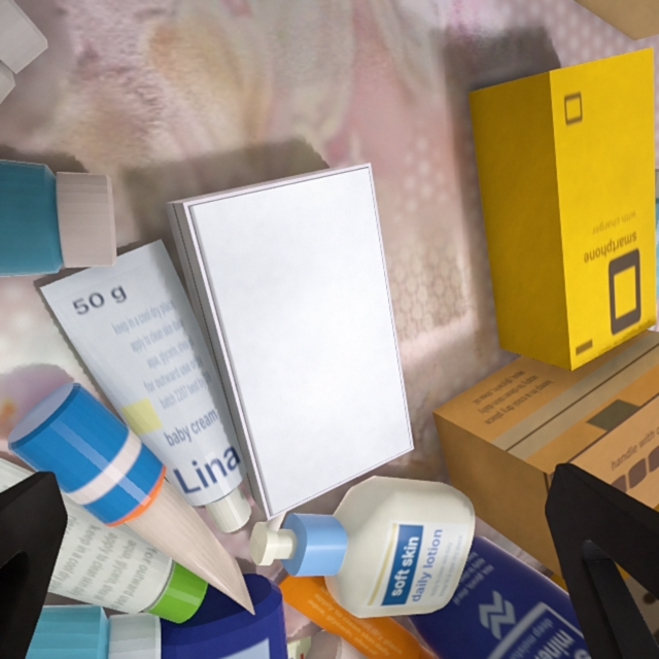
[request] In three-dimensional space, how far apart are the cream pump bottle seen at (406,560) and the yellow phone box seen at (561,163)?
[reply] 24.2 centimetres
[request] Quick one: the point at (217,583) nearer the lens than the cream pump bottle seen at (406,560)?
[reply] yes
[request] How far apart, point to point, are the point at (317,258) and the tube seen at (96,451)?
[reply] 12.9 centimetres
